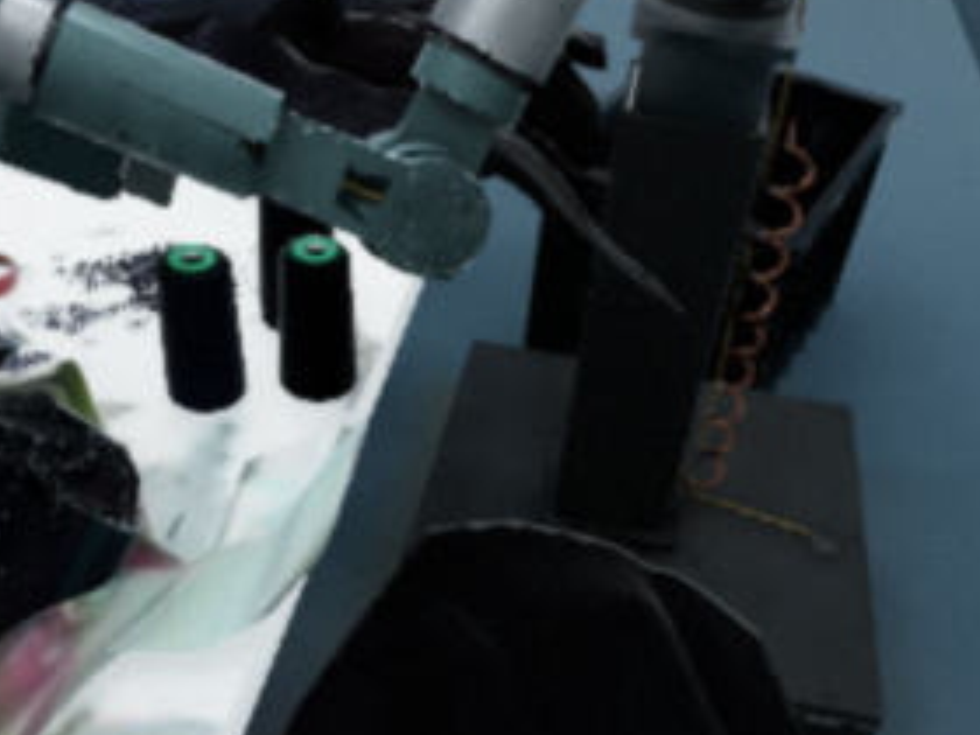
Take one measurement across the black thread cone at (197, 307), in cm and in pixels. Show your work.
Real size ≈ 11.4 cm
Opposite edges: (191, 245), (209, 412)
Size in pixels = √((209 − 191)² + (412 − 245)²) = 168 px
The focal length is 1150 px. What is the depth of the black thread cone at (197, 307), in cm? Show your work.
Depth = focal length × real size / size in pixels = 1150 × 11.4 / 168 = 78.0 cm
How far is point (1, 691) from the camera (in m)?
0.563
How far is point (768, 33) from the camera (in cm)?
102.0
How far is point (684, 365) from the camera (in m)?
1.235
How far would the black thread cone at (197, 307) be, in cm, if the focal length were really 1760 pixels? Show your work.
Depth = focal length × real size / size in pixels = 1760 × 11.4 / 168 = 119.4 cm
